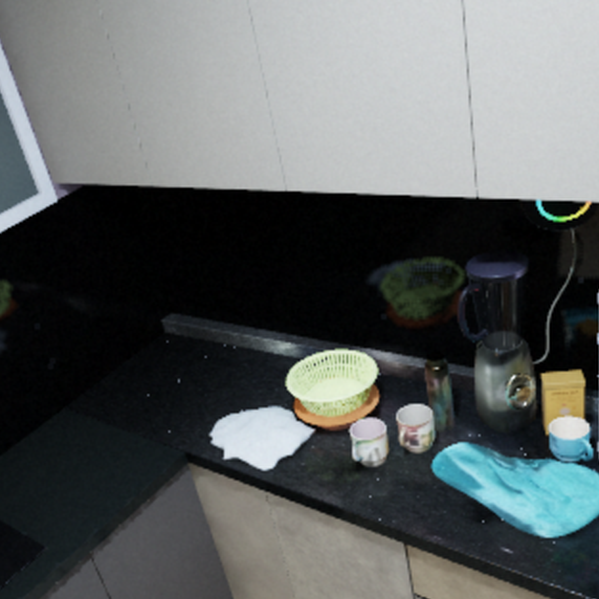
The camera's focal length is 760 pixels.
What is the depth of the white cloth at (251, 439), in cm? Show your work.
Actual span: about 24.0 cm
Opposite edges: (226, 459), (289, 411)
Apparent span = sqrt((289 - 226)^2 + (459 - 411)^2) = 79 px
Depth = focal length * actual span / apparent span = 760 * 24.0 / 79 = 230.9 cm
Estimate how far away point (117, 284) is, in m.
2.713
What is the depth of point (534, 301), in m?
1.897
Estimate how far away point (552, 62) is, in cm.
127.4
